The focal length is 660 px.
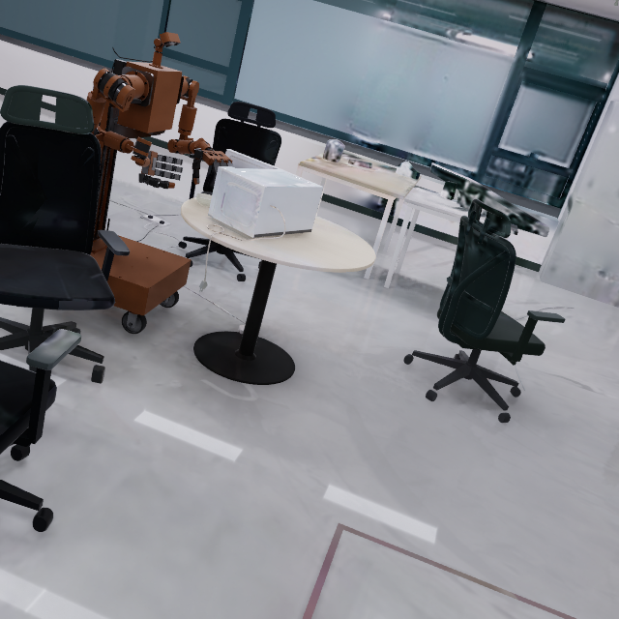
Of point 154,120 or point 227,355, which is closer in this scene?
point 154,120

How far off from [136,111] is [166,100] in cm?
19.0

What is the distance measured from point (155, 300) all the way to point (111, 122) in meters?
0.916

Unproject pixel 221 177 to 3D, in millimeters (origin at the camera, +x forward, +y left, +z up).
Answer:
(3069, 411, 613)

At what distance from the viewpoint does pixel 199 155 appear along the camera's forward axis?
3301mm

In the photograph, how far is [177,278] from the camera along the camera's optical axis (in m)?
3.687

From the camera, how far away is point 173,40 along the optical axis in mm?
3151

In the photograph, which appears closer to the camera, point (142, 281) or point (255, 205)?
point (255, 205)

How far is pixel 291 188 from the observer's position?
3.077 m

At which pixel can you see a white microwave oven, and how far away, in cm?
(234,197), 304.1 cm

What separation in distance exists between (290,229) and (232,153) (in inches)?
24.61

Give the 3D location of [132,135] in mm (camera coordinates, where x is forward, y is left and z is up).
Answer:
(3296, 881, 866)

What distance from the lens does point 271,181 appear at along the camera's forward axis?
306.6 centimetres

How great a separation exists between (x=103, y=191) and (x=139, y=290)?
0.610m

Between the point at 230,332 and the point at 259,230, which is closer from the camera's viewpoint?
the point at 259,230

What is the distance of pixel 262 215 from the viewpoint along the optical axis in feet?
9.817

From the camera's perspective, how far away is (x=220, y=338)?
12.107ft

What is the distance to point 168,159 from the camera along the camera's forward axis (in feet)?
11.138
